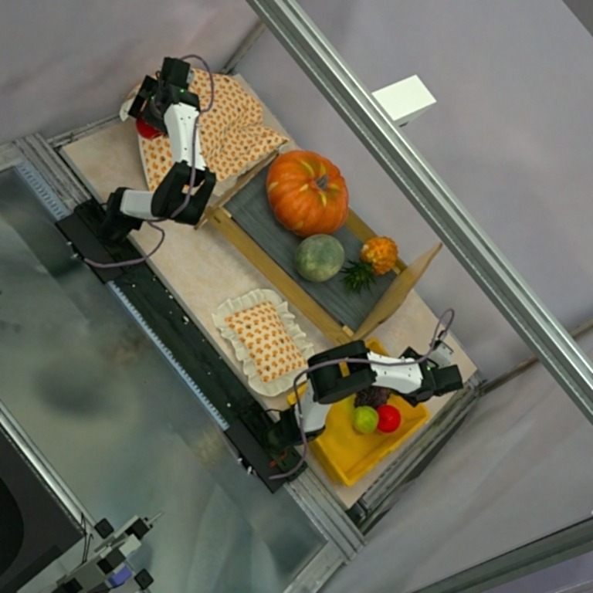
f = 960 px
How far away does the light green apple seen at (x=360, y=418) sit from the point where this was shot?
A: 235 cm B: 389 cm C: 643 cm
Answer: A
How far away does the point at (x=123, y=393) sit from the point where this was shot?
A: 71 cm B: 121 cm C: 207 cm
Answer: C
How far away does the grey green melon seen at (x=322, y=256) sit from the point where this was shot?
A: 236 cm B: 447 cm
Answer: A
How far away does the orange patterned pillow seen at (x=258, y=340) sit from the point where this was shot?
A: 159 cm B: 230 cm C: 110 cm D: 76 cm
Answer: B
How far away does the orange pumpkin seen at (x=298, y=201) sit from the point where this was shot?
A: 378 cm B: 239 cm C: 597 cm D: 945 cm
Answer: B
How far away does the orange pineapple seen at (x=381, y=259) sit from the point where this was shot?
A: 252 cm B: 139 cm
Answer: A
